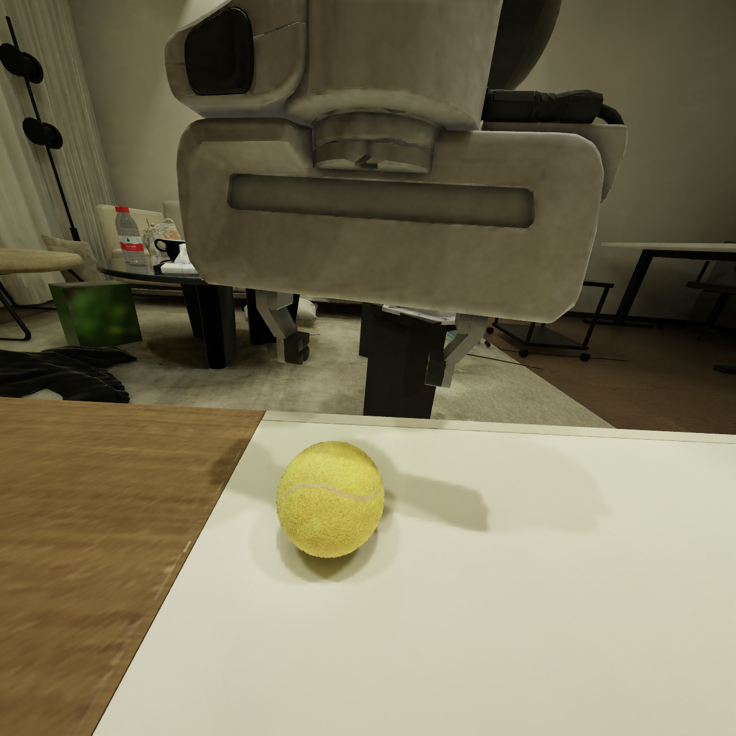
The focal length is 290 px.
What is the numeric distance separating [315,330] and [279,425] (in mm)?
1714

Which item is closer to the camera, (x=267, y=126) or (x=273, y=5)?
(x=273, y=5)

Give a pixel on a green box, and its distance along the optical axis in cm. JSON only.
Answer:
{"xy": [112, 312], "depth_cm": 140.7}

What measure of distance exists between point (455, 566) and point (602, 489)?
0.529 ft

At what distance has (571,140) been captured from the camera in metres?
0.112

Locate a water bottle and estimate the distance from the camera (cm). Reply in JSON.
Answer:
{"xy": [138, 256], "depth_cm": 119.0}

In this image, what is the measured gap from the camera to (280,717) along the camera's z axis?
0.116 metres

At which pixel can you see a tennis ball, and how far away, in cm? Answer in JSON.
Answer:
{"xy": [314, 497], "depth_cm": 14.9}

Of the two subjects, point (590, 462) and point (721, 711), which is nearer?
point (721, 711)

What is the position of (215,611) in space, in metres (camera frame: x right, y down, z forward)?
(-0.076, 0.122, 0.146)

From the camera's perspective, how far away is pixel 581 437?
0.316 metres

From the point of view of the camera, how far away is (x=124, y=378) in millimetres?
1168

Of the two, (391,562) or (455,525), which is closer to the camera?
(391,562)

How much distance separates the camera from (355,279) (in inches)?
5.77

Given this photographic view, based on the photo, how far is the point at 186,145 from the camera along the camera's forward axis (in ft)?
0.437

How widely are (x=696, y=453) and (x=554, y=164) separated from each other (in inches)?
14.55

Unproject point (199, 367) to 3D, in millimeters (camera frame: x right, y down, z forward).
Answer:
(-759, -4, 1313)

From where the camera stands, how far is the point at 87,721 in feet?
0.365

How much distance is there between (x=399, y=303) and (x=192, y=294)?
1719 millimetres

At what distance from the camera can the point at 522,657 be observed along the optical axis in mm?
139
